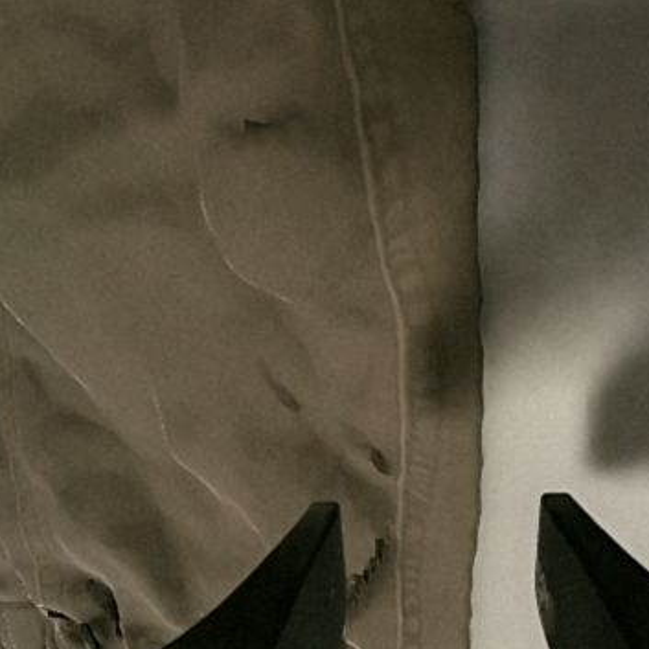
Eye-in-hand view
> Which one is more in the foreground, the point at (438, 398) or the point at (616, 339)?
The point at (616, 339)
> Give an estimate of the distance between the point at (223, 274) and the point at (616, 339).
0.09 metres
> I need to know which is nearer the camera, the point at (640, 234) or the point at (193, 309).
The point at (640, 234)
